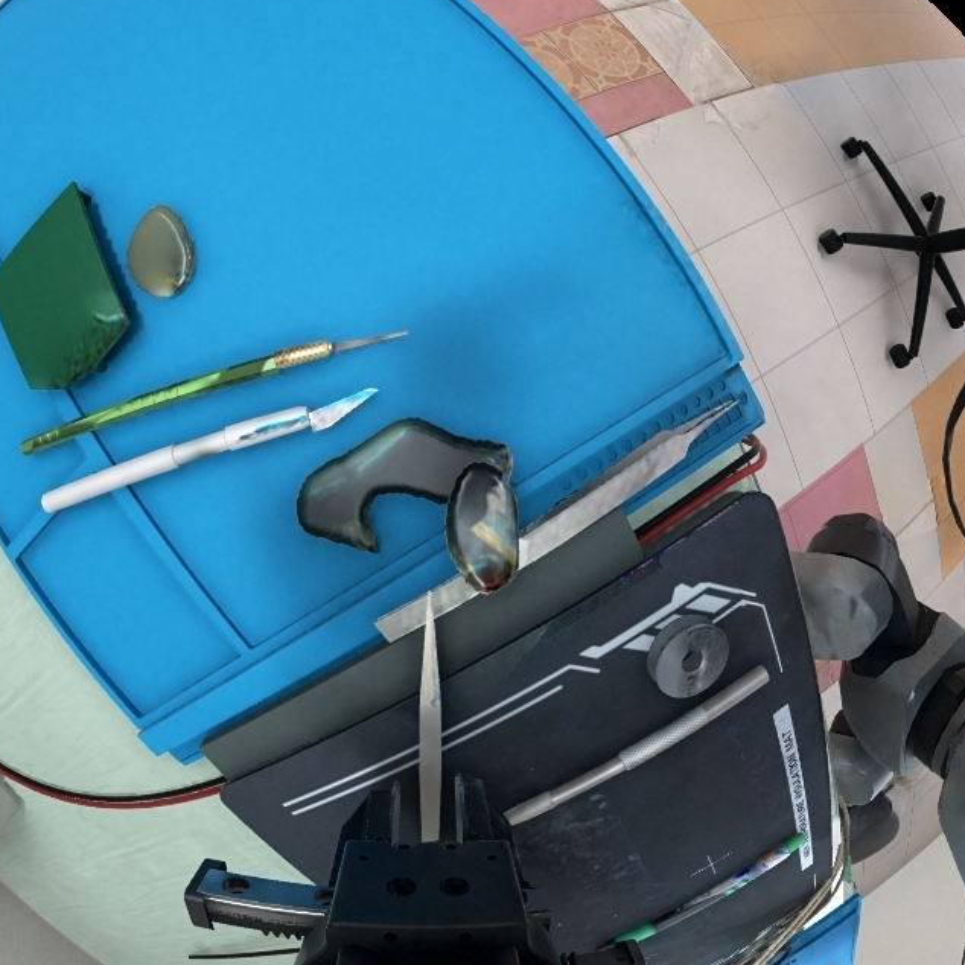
In the wrist camera image, what side-to-side and up-down translation aligns the tool tip with the spot at (719, 837), in centimetres?
=> Move 14.9 cm right and 6.4 cm down to align with the spot at (719, 837).
For alignment with the spot at (696, 813), is a rightward move of the end effector required? (yes/no)
=> yes
How much further along its pointing direction must the tool tip go to reach the level of the spot at (719, 837), in centimetres?
=> 2.0 cm from the fingertips.
does the tool need to go right to center on the spot at (757, 865)
(yes/no)
=> yes
